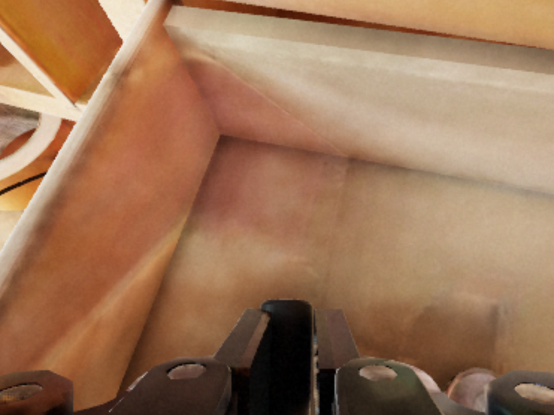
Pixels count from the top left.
(1) What's the as-the-crow-flies distance from point column 296, row 370 to point column 323, row 91, in centimetres? No need to be exact. Spell it out.
Solution: Eight centimetres.
(2) Tell me the distance between the camera and point column 144, row 148. Use centimetres. No need to be exact. Spell it out.
Solution: Eleven centimetres.
(3) How far away does point column 254, row 155 sit from the point where this was shot, in centimetres? No need to be exact. Spell it out.
Solution: Fifteen centimetres.
(4) Are the camera and point column 493, row 279 separated by more than 5 centimetres?
Solution: Yes.
(5) How far does point column 493, row 279 sit from point column 518, row 300, in centimetres? No need to be exact. Spell it out.
Solution: One centimetre.
(6) depth of point column 323, row 91
Use centimetres. No need to be exact. Spell it out.
Solution: Eleven centimetres.
(7) Judging from the image, how far is point column 254, row 155 from point column 144, row 148, in centimetres? No need to be exact. Spell it out.
Solution: Five centimetres.
